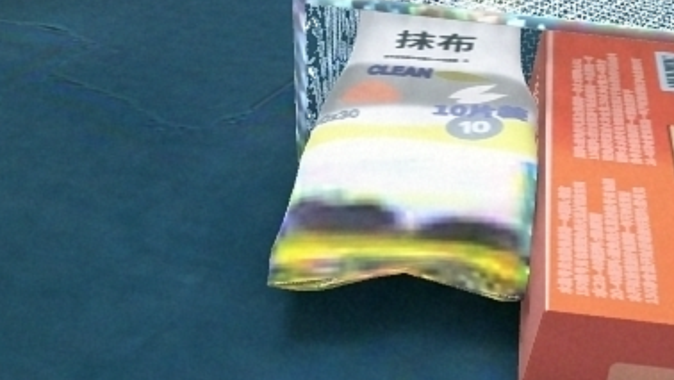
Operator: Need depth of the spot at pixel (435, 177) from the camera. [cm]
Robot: 36.6 cm
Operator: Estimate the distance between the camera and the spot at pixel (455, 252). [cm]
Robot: 34.9 cm
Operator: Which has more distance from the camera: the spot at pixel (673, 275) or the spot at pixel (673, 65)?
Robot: the spot at pixel (673, 65)
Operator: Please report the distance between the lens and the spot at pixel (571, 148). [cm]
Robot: 37.4 cm
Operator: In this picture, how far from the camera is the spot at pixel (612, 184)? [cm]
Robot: 35.3 cm
